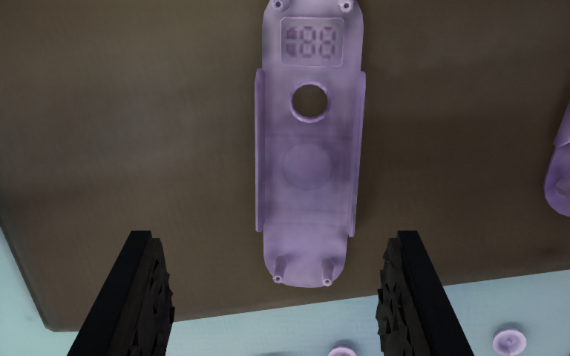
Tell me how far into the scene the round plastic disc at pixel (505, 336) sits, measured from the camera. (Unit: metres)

0.173 metres.

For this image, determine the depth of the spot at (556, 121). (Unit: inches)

5.5 inches.

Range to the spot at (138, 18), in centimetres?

13.9 centimetres.

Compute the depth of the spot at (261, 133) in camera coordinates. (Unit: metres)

0.143 metres.

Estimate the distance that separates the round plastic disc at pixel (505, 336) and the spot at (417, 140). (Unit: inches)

3.3 inches.

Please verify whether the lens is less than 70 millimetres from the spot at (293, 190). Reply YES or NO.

NO.

